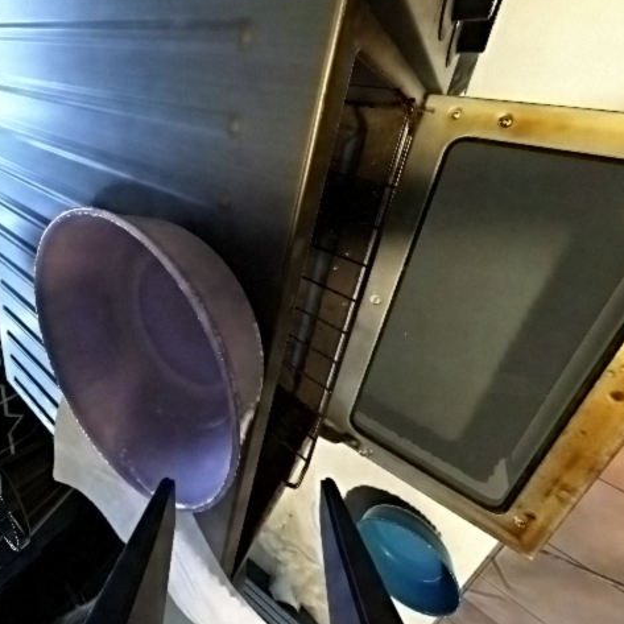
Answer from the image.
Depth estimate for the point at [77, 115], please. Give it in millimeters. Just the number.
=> 120
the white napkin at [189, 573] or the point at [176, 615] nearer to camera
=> white napkin at [189, 573]
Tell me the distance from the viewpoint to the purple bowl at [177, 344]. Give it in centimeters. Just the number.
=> 15.0
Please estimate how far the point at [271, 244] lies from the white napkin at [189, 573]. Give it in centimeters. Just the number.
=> 21.2
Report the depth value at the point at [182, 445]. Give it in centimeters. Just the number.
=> 14.8
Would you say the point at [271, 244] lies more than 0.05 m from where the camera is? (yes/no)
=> yes
